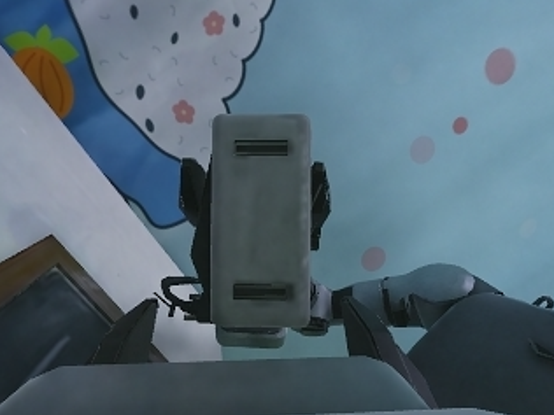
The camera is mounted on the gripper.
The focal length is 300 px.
How much farther point column 204, row 345 is than point column 493, row 345 from the camera: 0.187 metres.
The segment joining point column 333, row 48 and point column 356, row 317 has a length of 0.567 metres.
Of point column 118, row 72 and point column 356, row 317, the one in front from the camera's view is point column 356, row 317.
In this photo, of point column 28, row 251 and point column 333, row 48, the more distant one is point column 333, row 48.
Point column 265, row 249 has a depth from the camera of 0.144 metres.
The real-world distance between point column 265, row 249 and point column 118, row 72 is approximately 0.495 metres.
The 3D distance between point column 493, row 345 and point column 204, row 345 comes to 0.359 metres.
